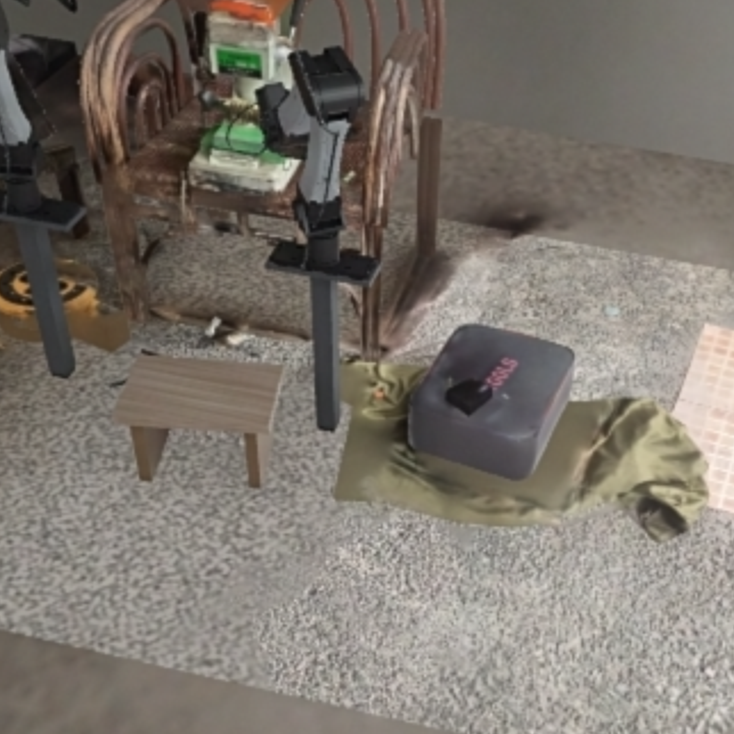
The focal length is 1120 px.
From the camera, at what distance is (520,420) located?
88.76 inches

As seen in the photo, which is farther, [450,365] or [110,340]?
[110,340]

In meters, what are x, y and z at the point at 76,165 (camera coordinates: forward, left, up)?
(2.974, 0.722, 0.500)

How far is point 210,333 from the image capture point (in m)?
2.722

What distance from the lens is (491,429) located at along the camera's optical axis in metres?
2.229

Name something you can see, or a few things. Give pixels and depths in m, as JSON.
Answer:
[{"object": "dark grey case", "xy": [525, 411], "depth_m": 2.279}, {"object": "wooden structure", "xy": [178, 390], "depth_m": 2.271}, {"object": "olive green cloth", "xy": [650, 477], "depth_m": 2.297}]

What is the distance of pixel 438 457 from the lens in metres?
2.329

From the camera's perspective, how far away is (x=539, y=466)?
233.2 centimetres

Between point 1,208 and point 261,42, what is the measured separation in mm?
611

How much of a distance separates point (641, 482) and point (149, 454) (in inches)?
39.60

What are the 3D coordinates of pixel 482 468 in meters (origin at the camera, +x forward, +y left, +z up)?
(2.292, -0.236, -0.208)

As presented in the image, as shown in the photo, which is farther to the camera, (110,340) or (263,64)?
(110,340)

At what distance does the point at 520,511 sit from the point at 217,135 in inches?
39.74

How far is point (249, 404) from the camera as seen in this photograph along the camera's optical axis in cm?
223.7

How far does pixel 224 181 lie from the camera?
8.006ft

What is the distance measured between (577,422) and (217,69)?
105.6cm

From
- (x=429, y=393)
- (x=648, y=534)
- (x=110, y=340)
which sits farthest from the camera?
(x=110, y=340)

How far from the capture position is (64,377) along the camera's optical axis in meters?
2.590
